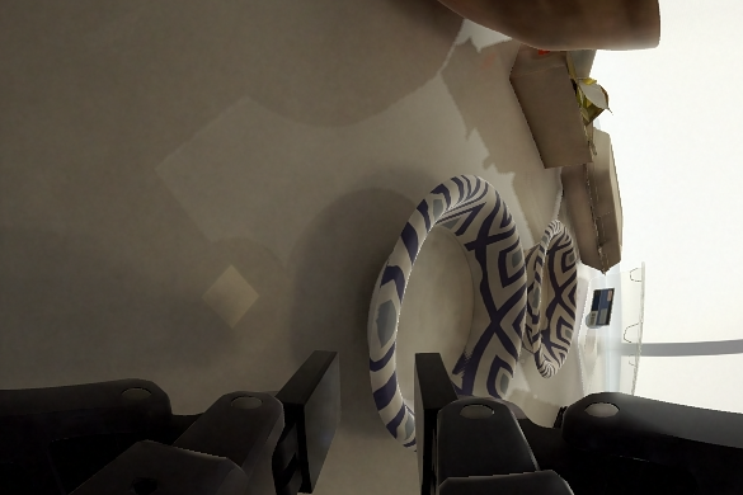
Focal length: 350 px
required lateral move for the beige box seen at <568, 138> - Right.
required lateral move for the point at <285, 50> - Left.
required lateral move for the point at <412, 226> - Right.
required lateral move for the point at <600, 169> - Right.
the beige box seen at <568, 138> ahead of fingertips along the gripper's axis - 25.2 cm.
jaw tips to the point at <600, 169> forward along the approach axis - 31.4 cm.
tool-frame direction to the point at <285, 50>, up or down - Up.
